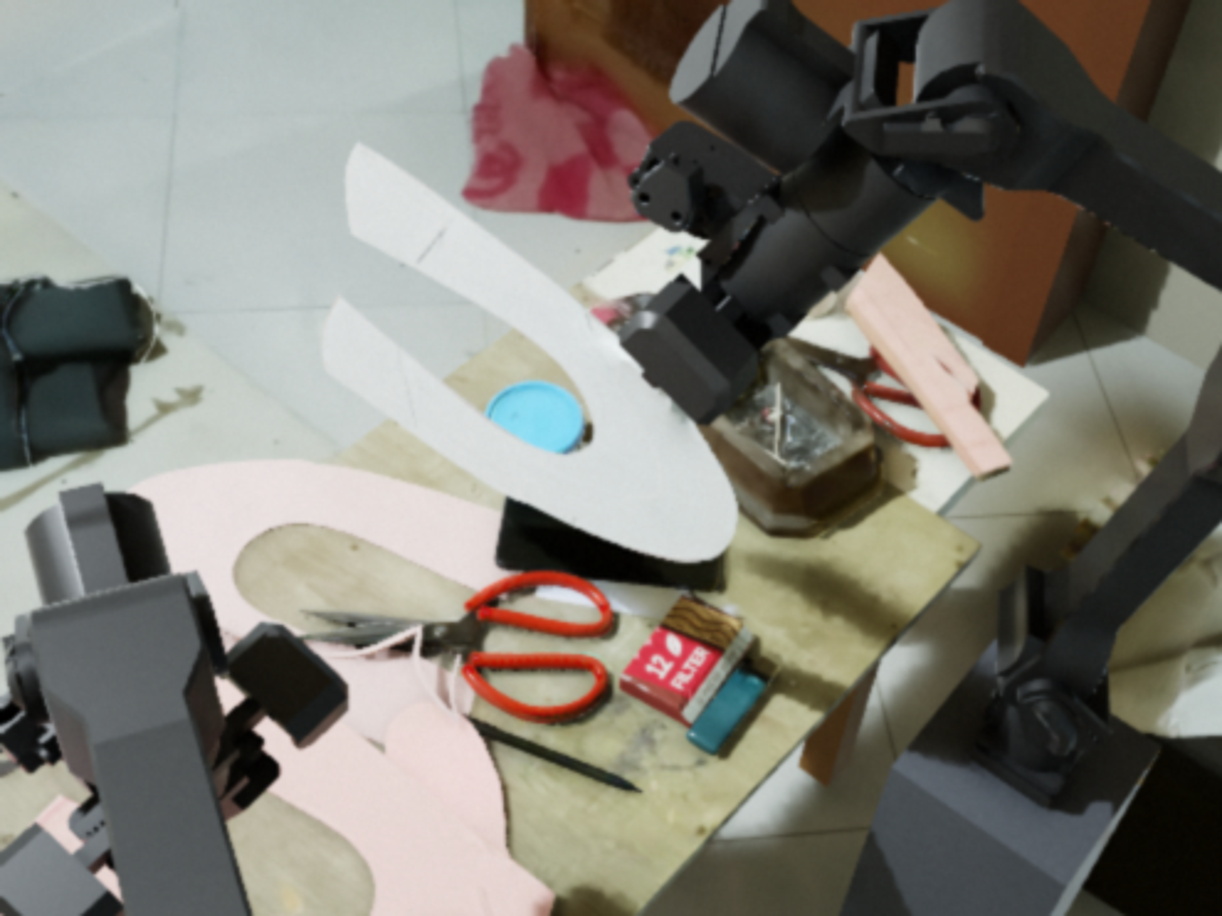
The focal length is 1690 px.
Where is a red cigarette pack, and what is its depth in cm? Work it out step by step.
Pixel: (704, 645)
Edges: (651, 634), (723, 685)
Size in pixels = sqrt((723 - 651)^2 + (685 - 634)^2) = 88 px
Actual size ≈ 6.1 cm
Distance = focal length * actual size / size in pixels = 1690 * 6.1 / 88 = 117.1 cm
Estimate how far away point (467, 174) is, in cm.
238.2
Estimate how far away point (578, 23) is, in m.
2.41
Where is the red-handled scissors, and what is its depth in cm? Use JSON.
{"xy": [845, 369], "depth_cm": 137.3}
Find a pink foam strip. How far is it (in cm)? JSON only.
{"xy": [922, 371], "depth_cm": 136.3}
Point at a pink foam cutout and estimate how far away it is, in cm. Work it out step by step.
Pixel: (450, 751)
Edges: (439, 800), (486, 746)
Size in pixels = sqrt((486 - 439)^2 + (800 - 746)^2) = 72 px
Actual size ≈ 4.6 cm
Distance = focal length * actual size / size in pixels = 1690 * 4.6 / 72 = 108.0 cm
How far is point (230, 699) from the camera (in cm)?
110.5
